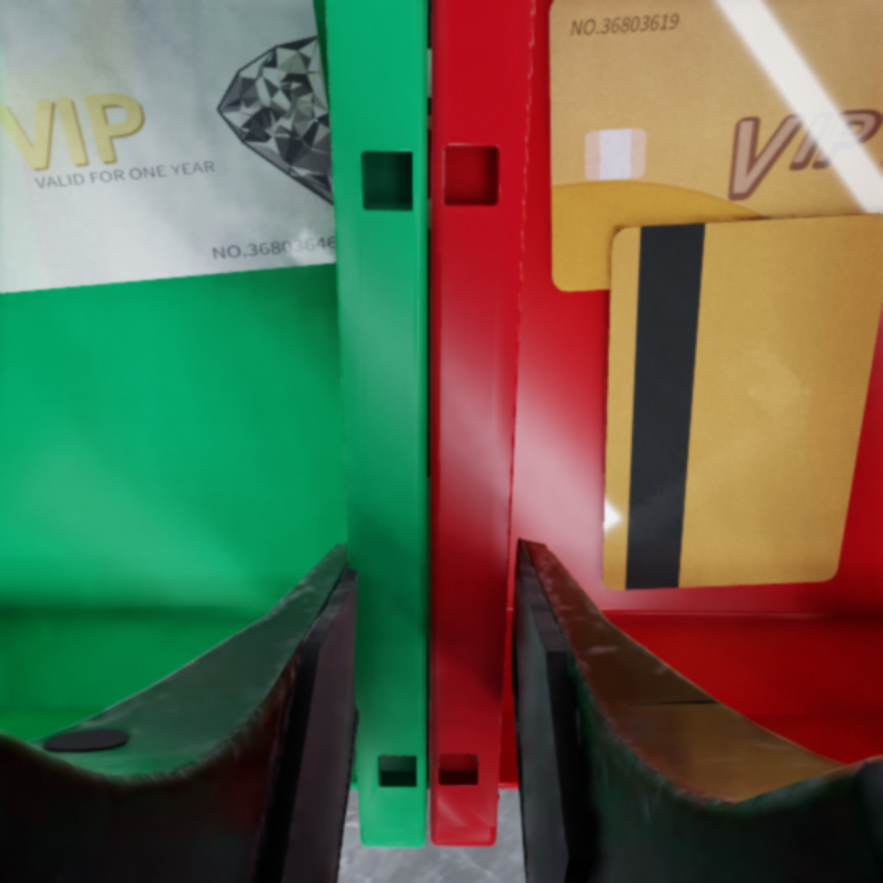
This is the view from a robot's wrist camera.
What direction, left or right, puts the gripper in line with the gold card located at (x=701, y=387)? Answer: Right.
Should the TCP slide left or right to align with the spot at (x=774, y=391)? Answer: Right.
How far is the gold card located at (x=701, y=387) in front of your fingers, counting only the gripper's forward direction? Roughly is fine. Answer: About 6cm.
